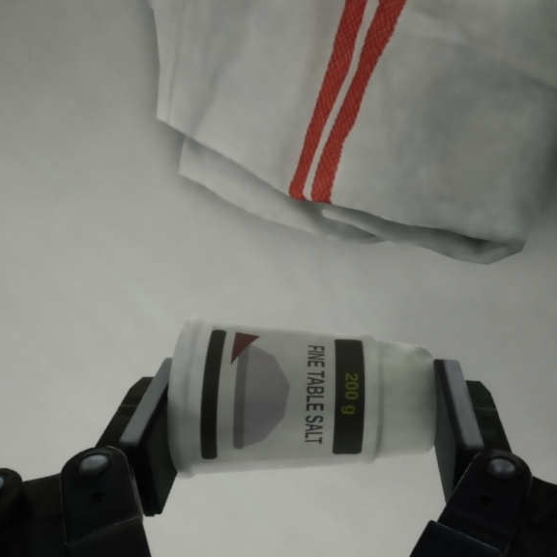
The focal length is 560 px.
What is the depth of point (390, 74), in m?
0.183
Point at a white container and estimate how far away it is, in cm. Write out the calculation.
Pixel: (335, 386)
Edge pixels: (168, 397), (435, 397)
Size in pixels = 435 - 168 = 267 px
True size ≈ 6.7 cm
Depth = focal length × true size / size in pixels = 560 × 6.7 / 267 = 14.1 cm
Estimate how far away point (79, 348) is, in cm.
30.5
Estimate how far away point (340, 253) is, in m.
0.260
